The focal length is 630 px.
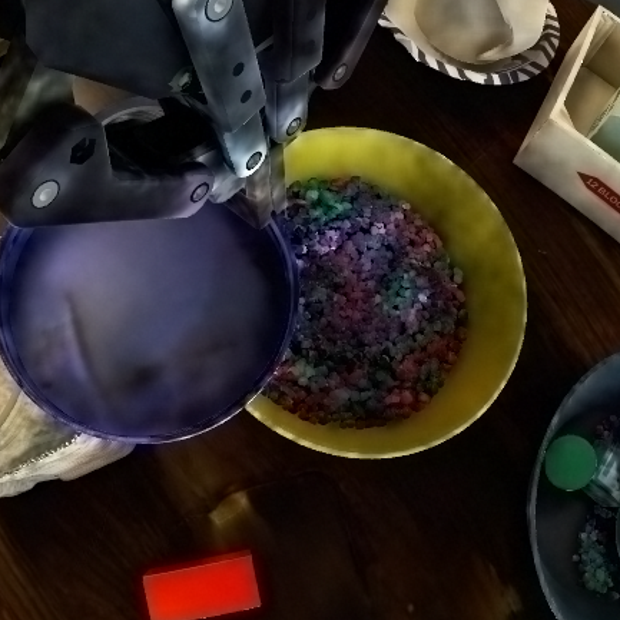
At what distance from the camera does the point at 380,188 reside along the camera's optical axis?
36.9 cm

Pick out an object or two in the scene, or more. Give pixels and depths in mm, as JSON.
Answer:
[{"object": "cream cup", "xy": [497, 13], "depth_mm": 381}, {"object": "yellow bowl", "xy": [486, 373], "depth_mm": 325}]

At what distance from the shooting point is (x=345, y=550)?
13.57 inches

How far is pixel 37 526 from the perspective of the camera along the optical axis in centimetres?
32.7

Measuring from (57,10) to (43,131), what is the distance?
0.023 m

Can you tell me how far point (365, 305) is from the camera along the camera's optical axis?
0.362 metres

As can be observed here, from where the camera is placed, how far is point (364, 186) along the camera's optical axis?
0.366m

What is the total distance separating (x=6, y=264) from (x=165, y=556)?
0.707ft

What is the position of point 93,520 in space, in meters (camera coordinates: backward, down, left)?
(-0.332, 0.120, 0.122)

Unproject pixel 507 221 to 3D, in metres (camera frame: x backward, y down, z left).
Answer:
(-0.411, -0.061, -0.133)

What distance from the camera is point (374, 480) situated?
0.357 m

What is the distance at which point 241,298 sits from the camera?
199mm

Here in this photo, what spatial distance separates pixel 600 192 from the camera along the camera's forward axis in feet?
1.275

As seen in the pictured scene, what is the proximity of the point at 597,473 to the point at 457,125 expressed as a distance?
0.242m

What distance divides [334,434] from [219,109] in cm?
21.7
